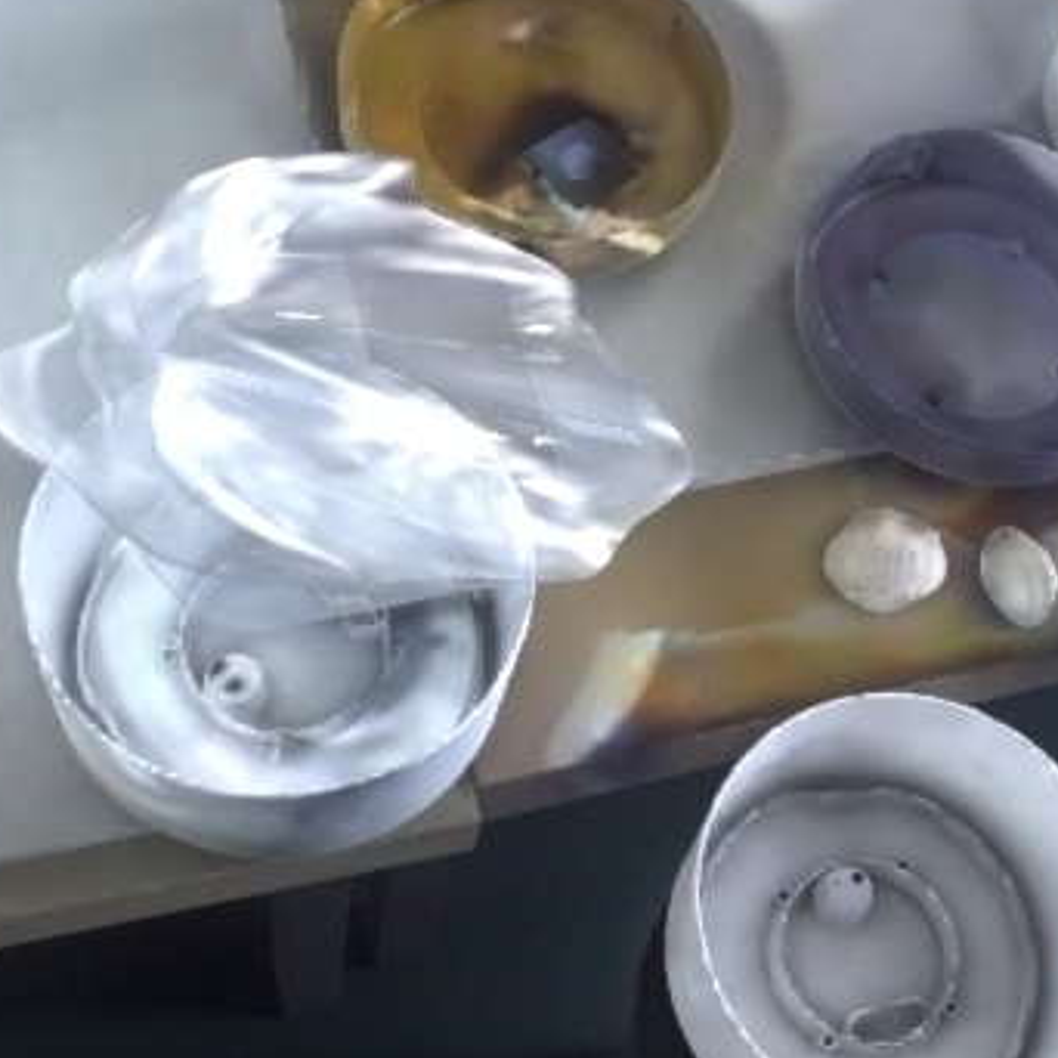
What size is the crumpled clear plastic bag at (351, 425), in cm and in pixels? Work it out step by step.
Actual size: about 16.9 cm
Edges: (145, 219), (510, 584)
Size in the image = sqrt((510 - 145)^2 + (584 - 219)^2) = 516 px
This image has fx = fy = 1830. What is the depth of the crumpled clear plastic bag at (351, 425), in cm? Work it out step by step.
Distance = focal length * actual size / size in the image = 1830 * 16.9 / 516 = 59.9 cm
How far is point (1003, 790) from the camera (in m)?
0.770
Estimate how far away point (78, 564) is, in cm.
69.0
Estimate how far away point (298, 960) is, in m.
1.205
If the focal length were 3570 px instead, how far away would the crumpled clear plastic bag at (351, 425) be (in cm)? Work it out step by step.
Distance = focal length * actual size / size in the image = 3570 * 16.9 / 516 = 116.9 cm
